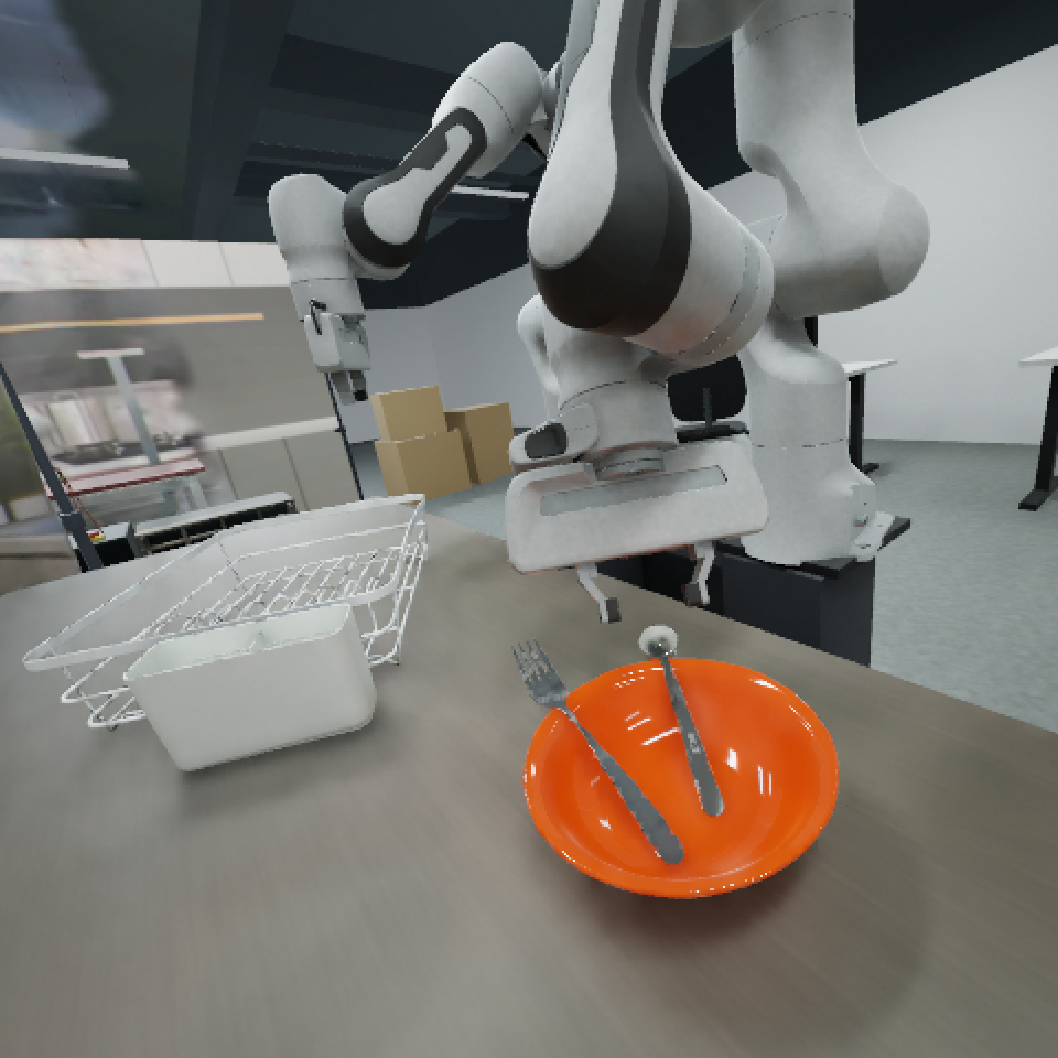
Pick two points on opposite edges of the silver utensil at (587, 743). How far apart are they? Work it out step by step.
Actual size ≈ 15.9 cm
Edges: (520, 649), (675, 865)
Size in the image = √((675 − 520)² + (865 − 649)²) = 266 px
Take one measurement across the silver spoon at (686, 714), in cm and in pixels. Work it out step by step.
Actual size ≈ 13.3 cm
Edges: (652, 626), (722, 805)
Size in the image = √((722 − 652)² + (805 − 626)²) = 192 px
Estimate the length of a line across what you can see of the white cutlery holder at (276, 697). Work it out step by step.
Actual size ≈ 10.5 cm
Edges: (235, 626), (266, 751)
Size in the image = √((266 − 235)² + (751 − 626)²) = 129 px
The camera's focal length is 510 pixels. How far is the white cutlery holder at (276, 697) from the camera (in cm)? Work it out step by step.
Depth = focal length × actual size / size in the image = 510 × 10.5 / 129 = 41.5 cm
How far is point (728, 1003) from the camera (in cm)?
22.2
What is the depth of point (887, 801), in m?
0.305
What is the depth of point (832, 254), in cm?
48.5
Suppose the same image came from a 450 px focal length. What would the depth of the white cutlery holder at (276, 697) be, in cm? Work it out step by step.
Depth = focal length × actual size / size in the image = 450 × 10.5 / 129 = 36.6 cm
